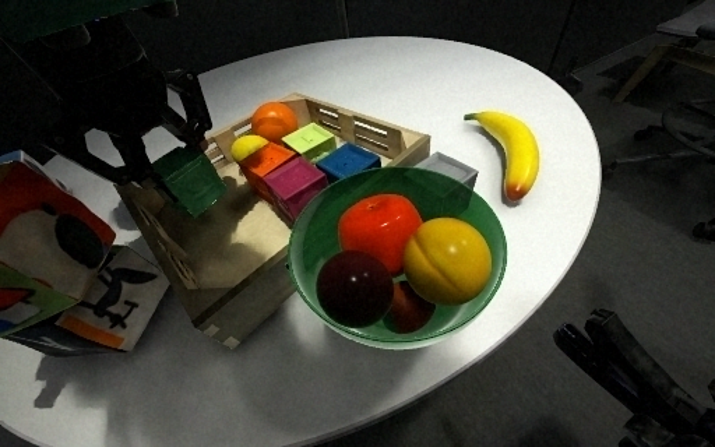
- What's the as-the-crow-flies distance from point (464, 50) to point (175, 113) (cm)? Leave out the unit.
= 64.2
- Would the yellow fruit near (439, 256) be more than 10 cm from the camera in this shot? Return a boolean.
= True
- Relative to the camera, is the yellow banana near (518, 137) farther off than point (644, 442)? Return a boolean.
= True
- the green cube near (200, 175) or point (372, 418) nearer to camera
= point (372, 418)
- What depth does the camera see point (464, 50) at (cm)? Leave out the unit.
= 62.6
